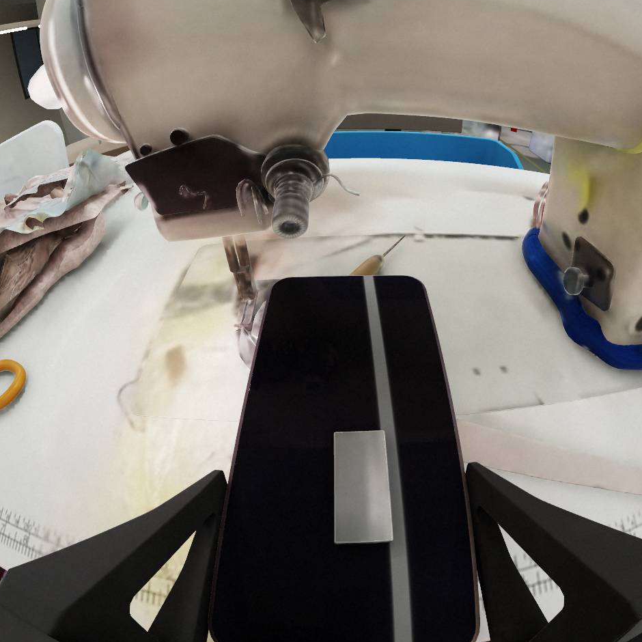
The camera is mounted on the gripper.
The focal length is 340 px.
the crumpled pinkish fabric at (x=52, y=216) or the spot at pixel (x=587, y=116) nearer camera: The spot at pixel (x=587, y=116).
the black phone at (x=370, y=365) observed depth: 13.1 centimeters.
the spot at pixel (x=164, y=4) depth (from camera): 6.7 centimeters.
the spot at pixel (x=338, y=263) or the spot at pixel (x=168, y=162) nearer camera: The spot at pixel (x=168, y=162).
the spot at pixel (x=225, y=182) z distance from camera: 13.0 centimeters.
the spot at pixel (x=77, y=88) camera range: 8.6 centimeters.
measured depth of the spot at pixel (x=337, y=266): 26.8 centimeters.
